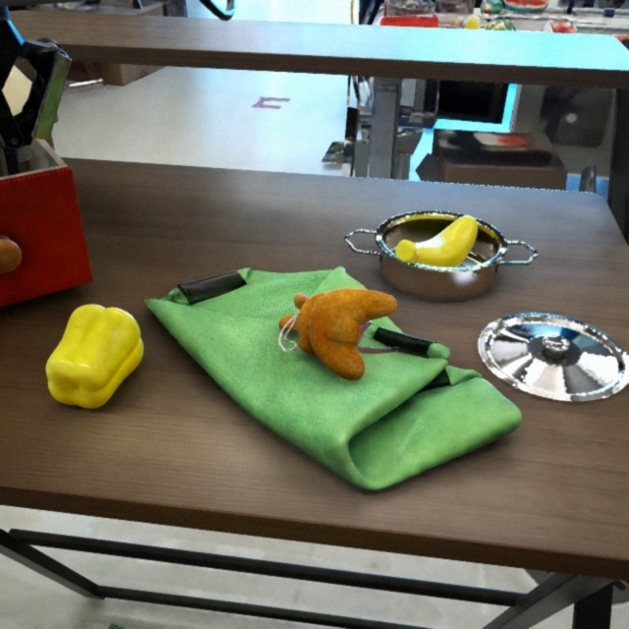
Taking 90 cm as the threshold, is the orange plush toy @ [343, 310] beyond it from the camera? No.
Please tell me the depth of the point at [442, 603] as seen from the camera. 113.1 cm.
What is the Euclidean distance between the yellow pepper @ [78, 360] and the yellow banana @ [457, 243]? 29.6 cm.
The steel pot lid @ [583, 370] is how far from the orange plush toy @ [343, 310]? 16.7 cm.
Which one is less deep in the scene, the yellow banana @ [457, 243] or the yellow pepper @ [78, 360]? The yellow pepper.
In this image, is the steel pot lid @ [583, 370] over 22 cm away from the camera? Yes.
Is the point at [238, 420] at less than 20 cm from the camera? No.
